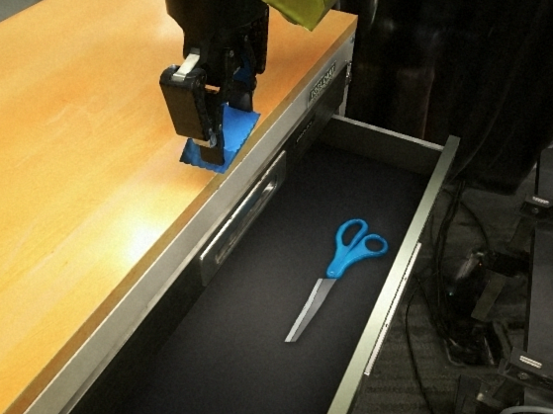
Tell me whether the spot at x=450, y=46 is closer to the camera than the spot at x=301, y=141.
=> no
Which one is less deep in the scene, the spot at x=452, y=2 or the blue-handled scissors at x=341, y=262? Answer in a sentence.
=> Of the spot at x=452, y=2 and the blue-handled scissors at x=341, y=262, the shallower in depth is the blue-handled scissors at x=341, y=262.
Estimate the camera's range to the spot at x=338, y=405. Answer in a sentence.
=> Along the camera's viewing axis, the spot at x=338, y=405 is 497 mm out.
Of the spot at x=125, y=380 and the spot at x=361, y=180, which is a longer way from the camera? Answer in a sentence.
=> Between the spot at x=125, y=380 and the spot at x=361, y=180, the one lying at greater depth is the spot at x=361, y=180.
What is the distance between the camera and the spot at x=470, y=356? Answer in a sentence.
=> The camera sees the spot at x=470, y=356 at a depth of 1355 mm.
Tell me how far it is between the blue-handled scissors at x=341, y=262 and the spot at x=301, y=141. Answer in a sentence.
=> The Euclidean distance from the blue-handled scissors at x=341, y=262 to the spot at x=301, y=141 measures 174 mm.
